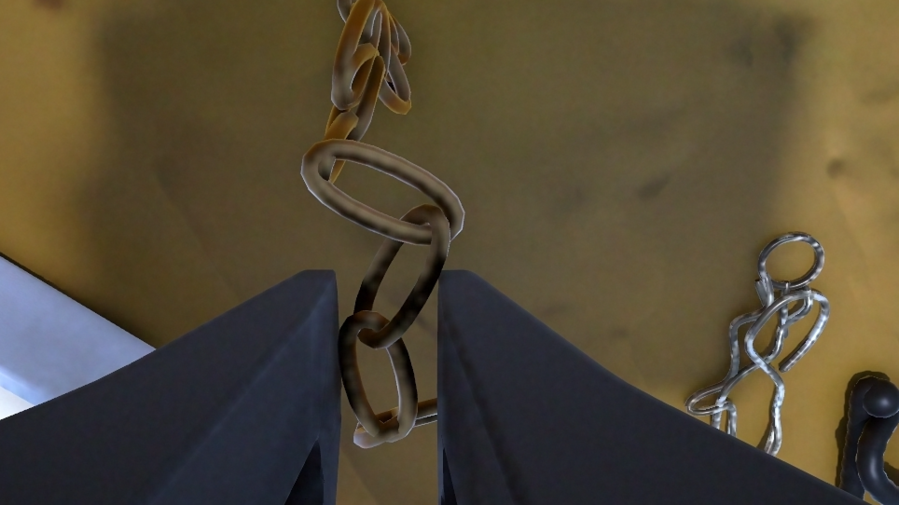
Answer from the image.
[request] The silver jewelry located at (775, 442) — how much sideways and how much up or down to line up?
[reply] Move 7.0 centimeters right and 7.2 centimeters down.
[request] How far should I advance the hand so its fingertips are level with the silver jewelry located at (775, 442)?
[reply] 6.9 centimeters ahead.
